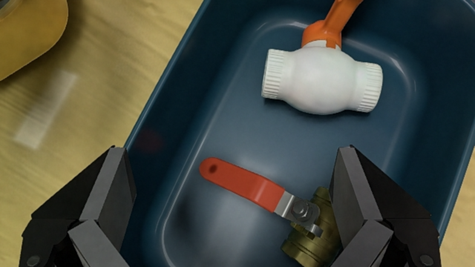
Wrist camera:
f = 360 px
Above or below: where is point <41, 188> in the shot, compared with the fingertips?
below
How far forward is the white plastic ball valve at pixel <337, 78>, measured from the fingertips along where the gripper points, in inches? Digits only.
2.7
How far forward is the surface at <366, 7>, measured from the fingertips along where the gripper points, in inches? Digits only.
4.7
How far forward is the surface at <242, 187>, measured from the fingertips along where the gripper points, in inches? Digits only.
1.2
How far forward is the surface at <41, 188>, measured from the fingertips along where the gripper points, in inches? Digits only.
2.3
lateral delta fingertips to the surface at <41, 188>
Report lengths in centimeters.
left: 14.1
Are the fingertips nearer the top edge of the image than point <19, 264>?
yep
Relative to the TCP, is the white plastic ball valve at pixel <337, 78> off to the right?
yep
